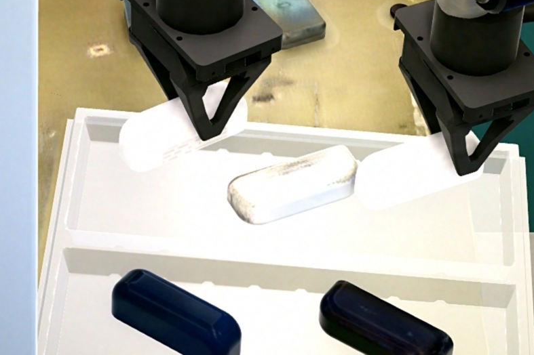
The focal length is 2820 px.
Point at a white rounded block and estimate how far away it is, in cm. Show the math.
Location: (258, 188)
Edge pixels: (286, 161), (302, 212)
Size in pixels = sqrt((302 - 286)^2 + (212 - 161)^2) = 53 px
Actual size ≈ 3.6 cm
Distance from the camera = focal length * actual size / size in pixels = 2820 * 3.6 / 53 = 191.5 cm
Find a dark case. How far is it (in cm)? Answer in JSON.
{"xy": [370, 336], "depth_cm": 178.9}
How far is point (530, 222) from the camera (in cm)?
294.1
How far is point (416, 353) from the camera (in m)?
1.778
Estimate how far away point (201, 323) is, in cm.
177.7
